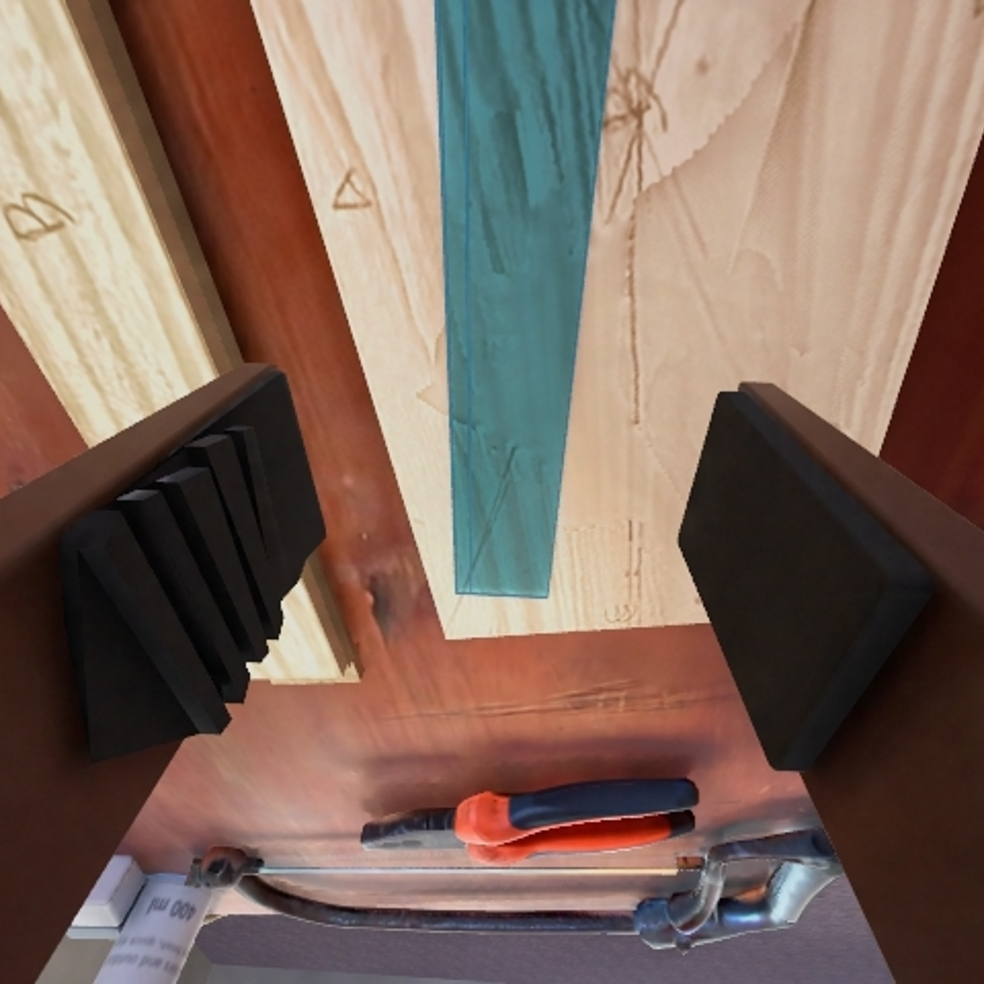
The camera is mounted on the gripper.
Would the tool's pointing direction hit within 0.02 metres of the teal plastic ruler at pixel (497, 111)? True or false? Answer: false
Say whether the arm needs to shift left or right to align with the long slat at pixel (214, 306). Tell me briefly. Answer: The long slat at pixel (214, 306)? left.
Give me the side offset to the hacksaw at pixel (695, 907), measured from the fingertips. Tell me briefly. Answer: For the hacksaw: 0.129 metres right.
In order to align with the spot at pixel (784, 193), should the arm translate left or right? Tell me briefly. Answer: Looks like right.
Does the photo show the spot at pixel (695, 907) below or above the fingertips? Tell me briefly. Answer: The spot at pixel (695, 907) appears below the fingertips in the photo.
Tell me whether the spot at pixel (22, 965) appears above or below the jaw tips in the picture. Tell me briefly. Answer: In the picture, the spot at pixel (22, 965) is below the jaw tips.
